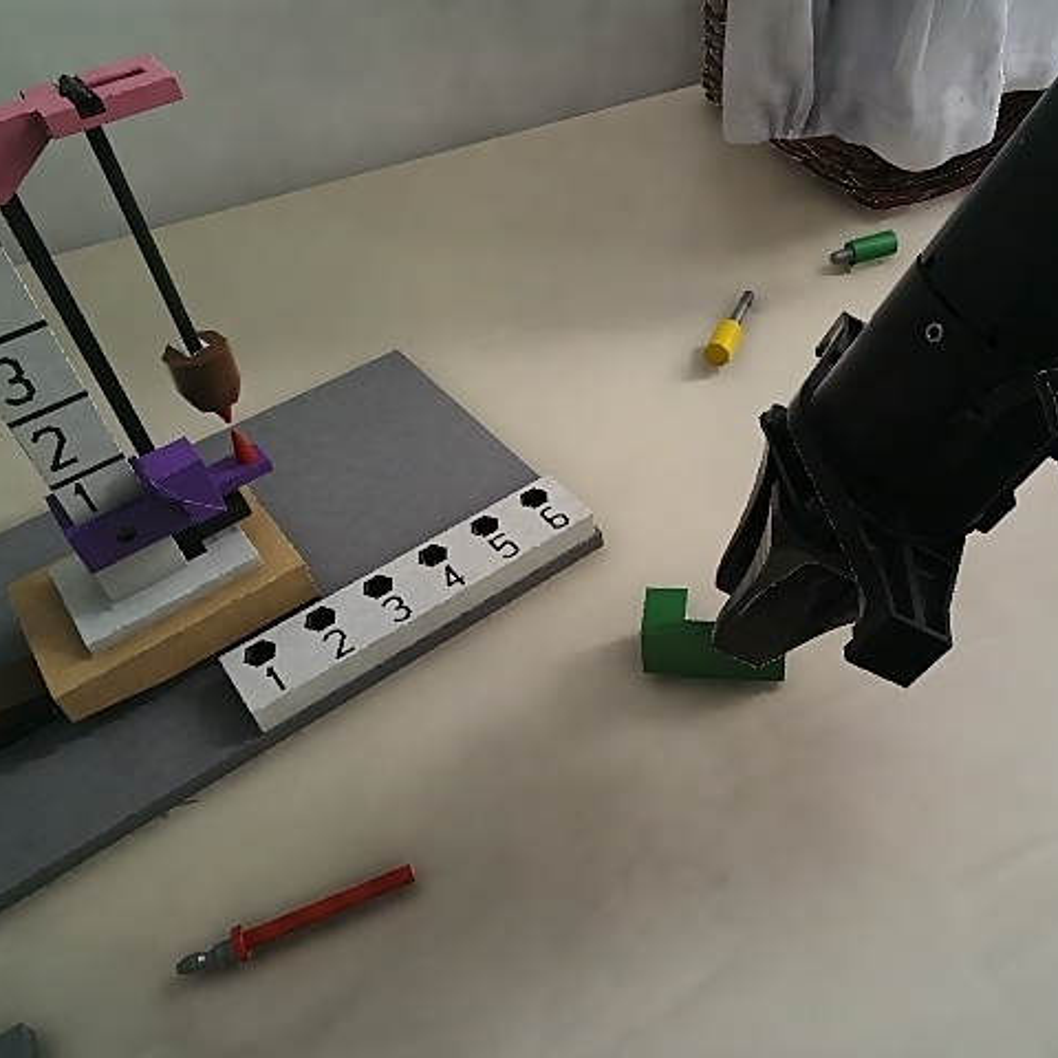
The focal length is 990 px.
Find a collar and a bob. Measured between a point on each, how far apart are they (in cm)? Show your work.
Collar: at (166, 472), depth: about 34.5 cm
Bob: at (219, 378), depth: about 35.8 cm
Gap across the image: about 3.7 cm
Depth gap = 35.8 - 34.5 = 1.3 cm
Distance = sqrt(gap across the image^2 + depth gap^2) = sqrt(3.7^2 + 1.3^2) = 3.9 cm
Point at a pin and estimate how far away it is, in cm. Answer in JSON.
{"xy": [732, 333], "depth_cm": 53.0}
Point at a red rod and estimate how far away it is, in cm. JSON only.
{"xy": [349, 898], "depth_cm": 33.0}
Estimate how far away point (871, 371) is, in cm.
28.0
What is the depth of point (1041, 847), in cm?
33.3
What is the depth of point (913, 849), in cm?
33.6
